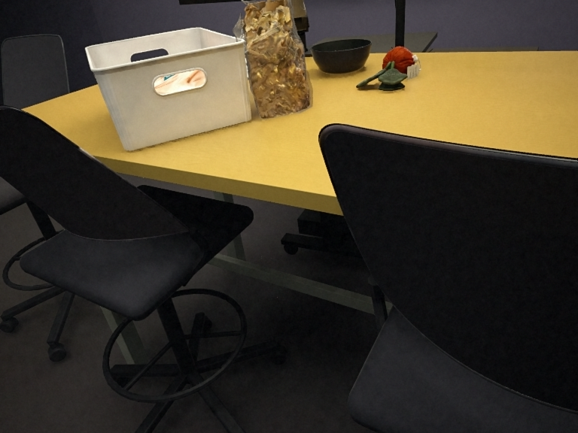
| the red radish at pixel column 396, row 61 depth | 102.2 cm |
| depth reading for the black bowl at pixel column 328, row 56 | 110.8 cm |
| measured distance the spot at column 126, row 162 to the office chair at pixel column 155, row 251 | 31.0 cm |
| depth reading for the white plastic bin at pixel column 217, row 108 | 83.6 cm |
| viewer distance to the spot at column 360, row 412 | 59.3 cm |
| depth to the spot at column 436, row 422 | 55.3 cm |
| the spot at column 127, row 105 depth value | 76.1 cm |
